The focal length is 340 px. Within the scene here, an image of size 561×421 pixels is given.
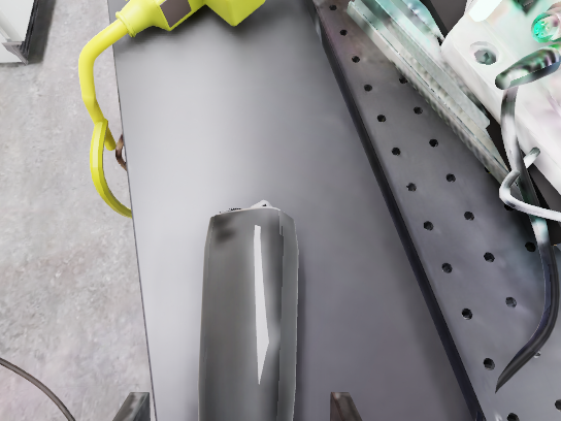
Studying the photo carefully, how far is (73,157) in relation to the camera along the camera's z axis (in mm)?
1030

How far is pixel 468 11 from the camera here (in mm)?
215

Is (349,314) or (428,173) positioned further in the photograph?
(428,173)

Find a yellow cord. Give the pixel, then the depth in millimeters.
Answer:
(95,158), 273 millimeters

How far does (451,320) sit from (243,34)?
24.2 cm

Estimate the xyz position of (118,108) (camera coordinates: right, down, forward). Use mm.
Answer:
(-542, -336, 1106)

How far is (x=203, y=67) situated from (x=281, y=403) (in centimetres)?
22.7

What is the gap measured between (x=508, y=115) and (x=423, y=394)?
14.8cm

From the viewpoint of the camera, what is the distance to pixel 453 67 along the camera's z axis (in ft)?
0.692

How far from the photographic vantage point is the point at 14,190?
0.975m

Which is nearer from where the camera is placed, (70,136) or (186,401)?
(186,401)

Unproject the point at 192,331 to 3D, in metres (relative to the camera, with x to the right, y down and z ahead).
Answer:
(-0.050, 0.068, 0.187)

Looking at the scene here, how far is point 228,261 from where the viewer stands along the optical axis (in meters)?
0.163

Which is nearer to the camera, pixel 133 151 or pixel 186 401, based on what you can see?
pixel 186 401

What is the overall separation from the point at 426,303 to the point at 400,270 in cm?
2.3

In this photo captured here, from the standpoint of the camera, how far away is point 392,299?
202mm

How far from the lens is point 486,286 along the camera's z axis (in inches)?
7.70

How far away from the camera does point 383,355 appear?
0.190 meters
